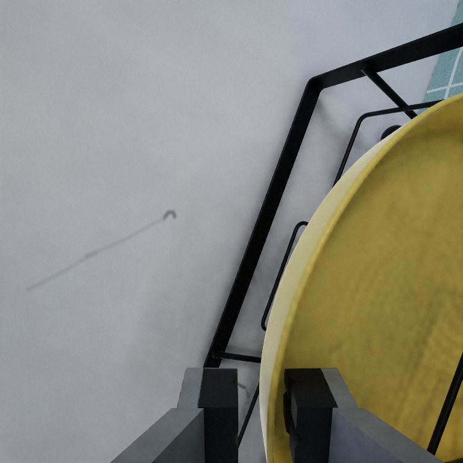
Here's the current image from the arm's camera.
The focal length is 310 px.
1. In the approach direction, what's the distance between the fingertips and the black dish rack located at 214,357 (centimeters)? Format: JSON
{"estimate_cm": 11.9}
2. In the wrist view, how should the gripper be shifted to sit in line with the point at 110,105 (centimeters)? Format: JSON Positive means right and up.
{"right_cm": -7.6, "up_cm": 9.8}
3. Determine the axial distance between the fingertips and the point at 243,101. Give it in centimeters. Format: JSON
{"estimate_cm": 14.2}
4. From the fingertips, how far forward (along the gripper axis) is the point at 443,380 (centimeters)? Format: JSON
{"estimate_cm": 6.6}
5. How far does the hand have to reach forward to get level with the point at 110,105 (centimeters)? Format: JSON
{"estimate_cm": 10.2}
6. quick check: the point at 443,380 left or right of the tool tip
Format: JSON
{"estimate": "right"}
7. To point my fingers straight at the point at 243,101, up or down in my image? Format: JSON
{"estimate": "up"}
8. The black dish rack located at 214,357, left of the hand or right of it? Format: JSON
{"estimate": "left"}
